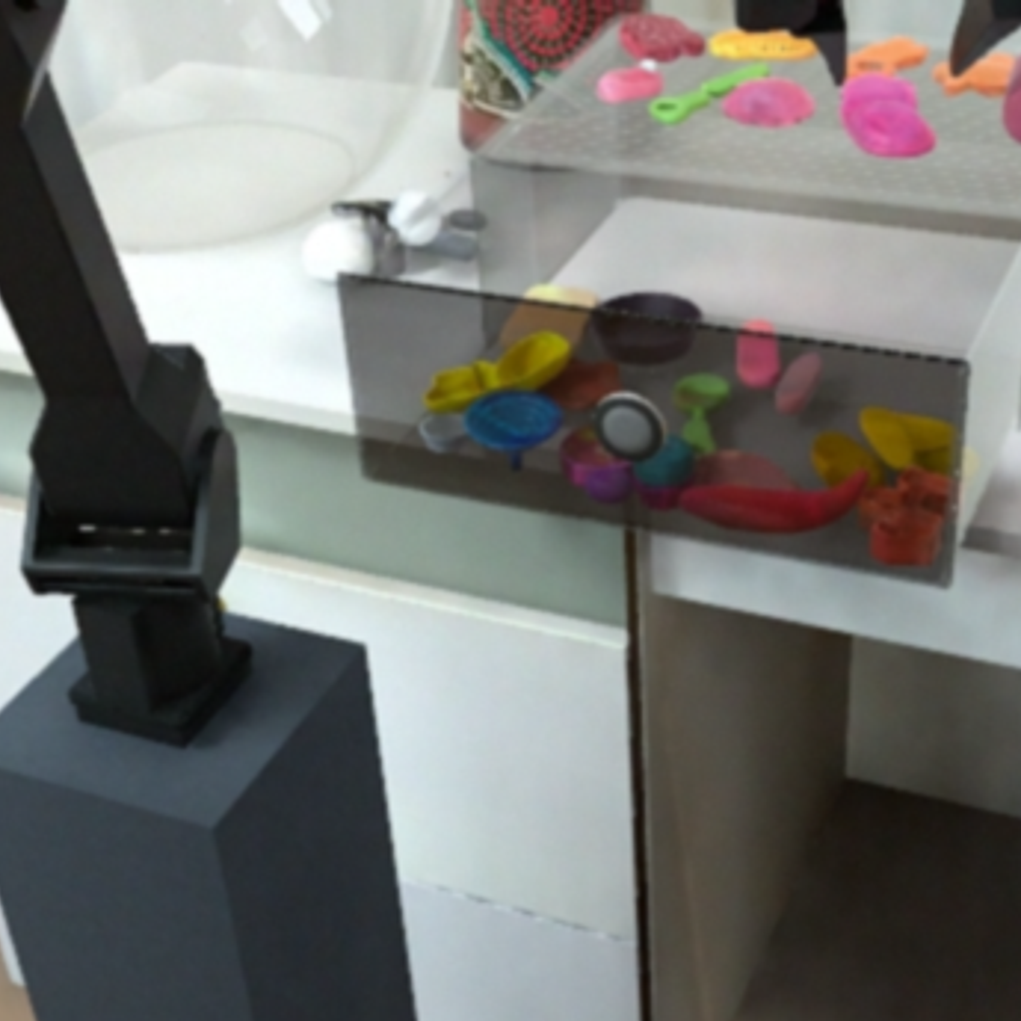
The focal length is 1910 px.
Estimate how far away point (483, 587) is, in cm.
116.5
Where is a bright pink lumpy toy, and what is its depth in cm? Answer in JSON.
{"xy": [898, 125], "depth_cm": 103.7}
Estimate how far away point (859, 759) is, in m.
1.71
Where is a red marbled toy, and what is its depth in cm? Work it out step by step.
Location: (664, 48)
Endpoints: (618, 38), (700, 38)
Size in the image = 700 - 618 = 82 px
True size ≈ 5.1 cm
Distance from the camera = focal length * true size / size in the image = 1910 * 5.1 / 82 = 118.8 cm
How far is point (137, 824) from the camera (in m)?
0.84
